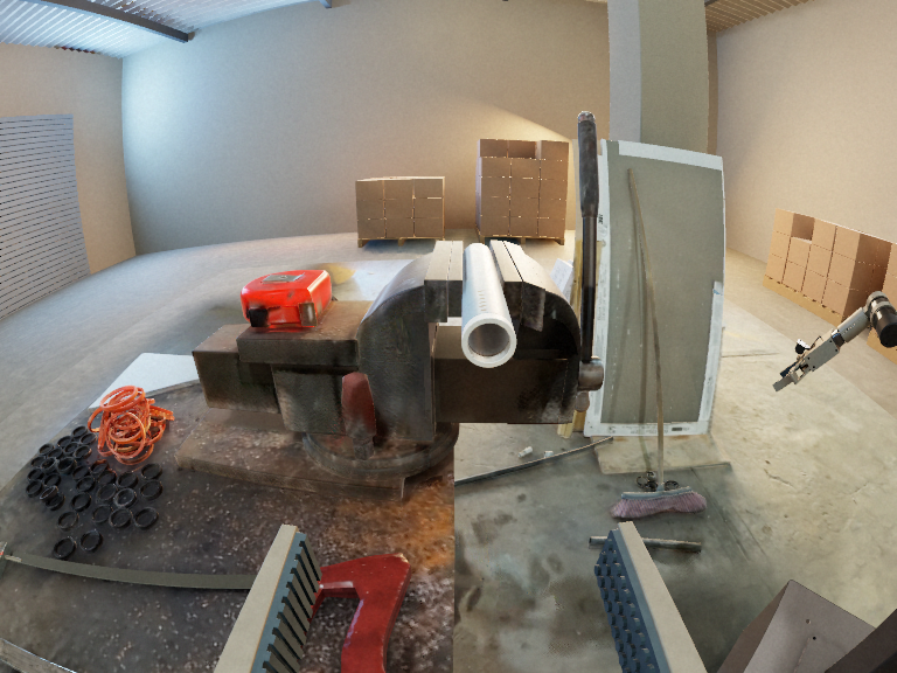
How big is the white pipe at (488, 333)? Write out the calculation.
Physical size ≈ 2.8 cm
Opposite edges: (488, 313), (488, 368)
Size in pixels = 368 - 313 = 55 px
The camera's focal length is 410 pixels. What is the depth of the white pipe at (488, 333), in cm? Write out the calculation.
Distance from the camera = focal length * physical size / size in pixels = 410 * 2.8 / 55 = 20.9 cm
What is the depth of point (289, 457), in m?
0.340
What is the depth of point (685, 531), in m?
1.094
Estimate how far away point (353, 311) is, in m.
0.361
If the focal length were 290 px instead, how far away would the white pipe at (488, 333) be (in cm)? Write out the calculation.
Distance from the camera = focal length * physical size / size in pixels = 290 * 2.8 / 55 = 14.8 cm
